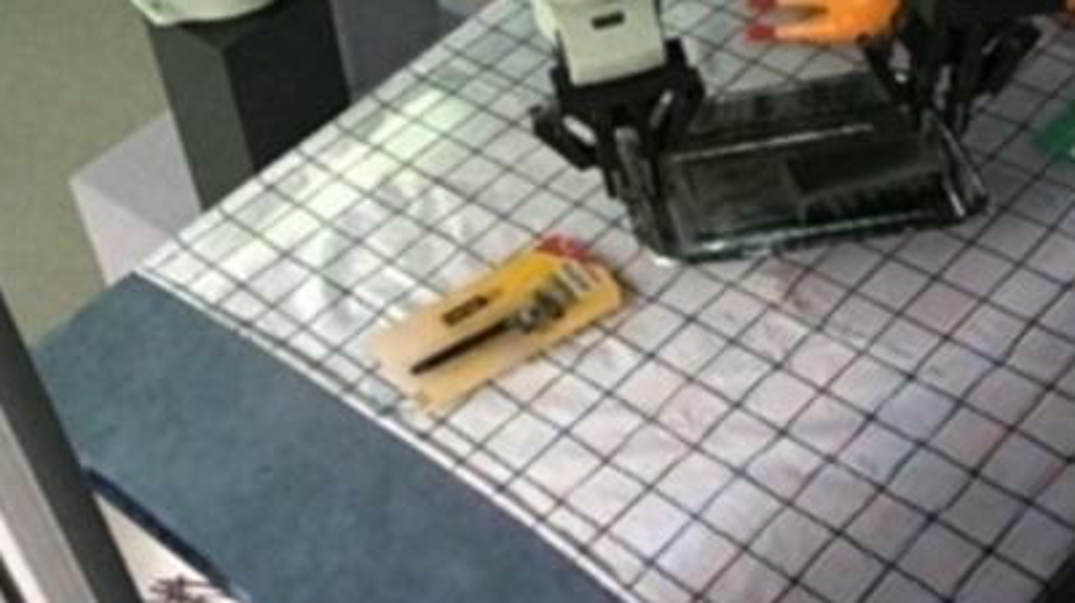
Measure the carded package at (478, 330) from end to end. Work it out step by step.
Actual size ≈ 18.3 cm
Edges: (394, 377), (598, 265)
Size in the image = √((598 − 394)² + (377 − 265)²) = 233 px
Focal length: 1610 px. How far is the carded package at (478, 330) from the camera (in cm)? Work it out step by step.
Distance from the camera = focal length × actual size ÷ size in the image = 1610 × 18.3 ÷ 233 = 126.5 cm
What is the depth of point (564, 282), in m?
1.240
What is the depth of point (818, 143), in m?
1.244
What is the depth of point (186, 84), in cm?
168.4
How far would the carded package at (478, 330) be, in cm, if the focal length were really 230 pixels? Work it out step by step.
Distance from the camera = focal length × actual size ÷ size in the image = 230 × 18.3 ÷ 233 = 18.1 cm
